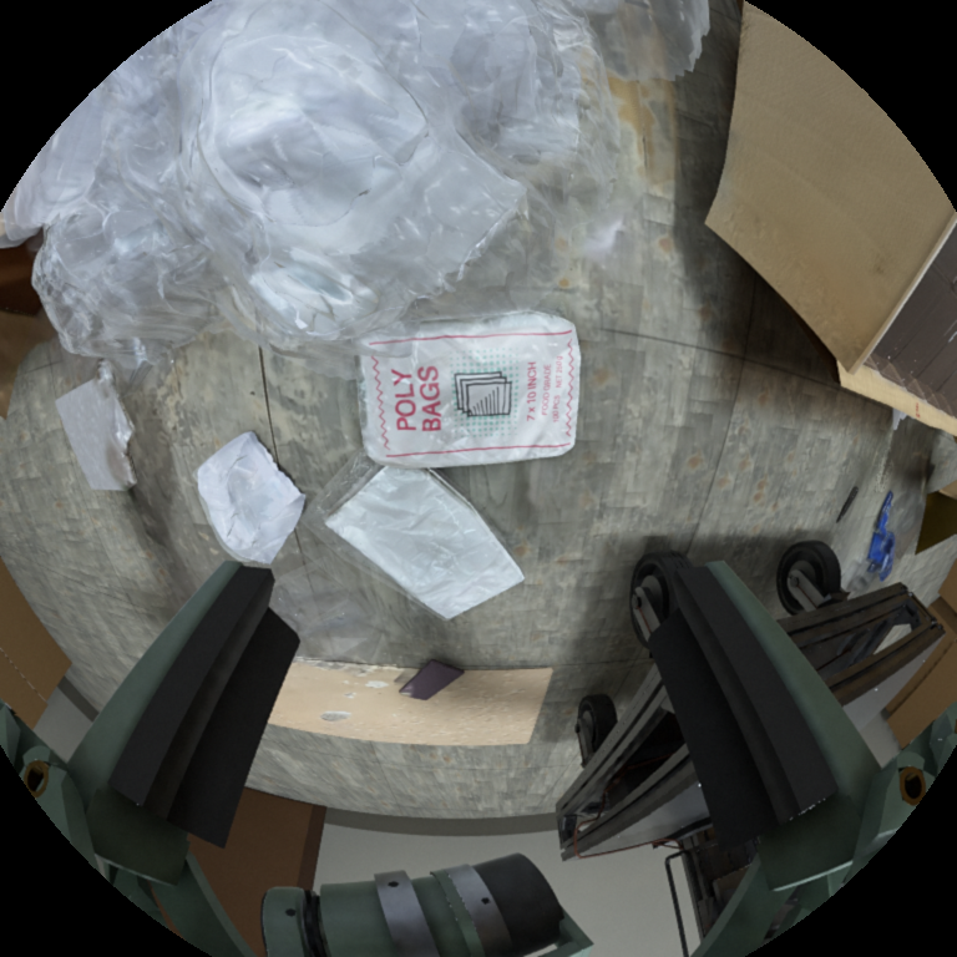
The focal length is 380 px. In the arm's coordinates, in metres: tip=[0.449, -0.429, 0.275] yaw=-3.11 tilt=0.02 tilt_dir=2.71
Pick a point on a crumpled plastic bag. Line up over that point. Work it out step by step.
Crumpled plastic bag: at (278, 146)
Where the gripper would land: (473, 358)
Offset right in the image ≈ -0.090 m
Offset up in the image ≈ 0.144 m
Image right, in the arm's axes = (cos(yaw), sin(yaw)) = (cos(-3.11), sin(-3.11)) = (-1.000, -0.032)
Image up, in the arm's axes = (-sin(yaw), cos(yaw)) = (0.032, -1.000)
Move = offset right × image right + offset up × image up = -0.090 × (-1.000, -0.032) + 0.144 × (0.032, -1.000) = (0.095, -0.141) m
New position = tip + move = (0.449, -0.429) + (0.095, -0.141) = (0.544, -0.570) m
Length of the move = √(0.095² + (-0.141)²) = 0.170 m
Lined up before the move (within 0.02 m)? 0.170 ≥ 0.02, so no
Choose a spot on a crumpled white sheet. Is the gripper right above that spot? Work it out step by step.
Crumpled white sheet: at (248, 525)
Where the gripper would land: (473, 358)
Offset right in the image ≈ -0.285 m
Offset up in the image ≈ -0.181 m
Image right, in the arm's axes = (cos(yaw), sin(yaw)) = (cos(-3.11), sin(-3.11)) = (-1.000, -0.032)
Image up, in the arm's axes = (-sin(yaw), cos(yaw)) = (0.032, -1.000)
Move = offset right × image right + offset up × image up = -0.285 × (-1.000, -0.032) + (-0.181) × (0.032, -1.000) = (0.279, 0.190) m
New position = tip + move = (0.449, -0.429) + (0.279, 0.190) = (0.728, -0.239) m
Length of the move = √(0.279² + 0.190²) = 0.338 m
Lined up (within 0.02 m)? 0.338 ≥ 0.02, so no
